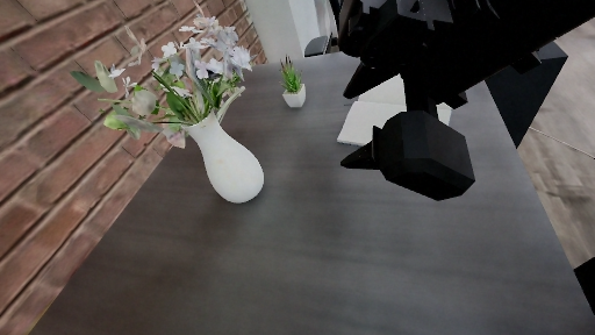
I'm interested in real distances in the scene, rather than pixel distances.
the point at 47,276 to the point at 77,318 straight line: 0.107 m
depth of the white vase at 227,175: 0.440 m
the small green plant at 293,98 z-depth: 0.674 m
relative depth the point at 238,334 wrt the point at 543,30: 0.231 m
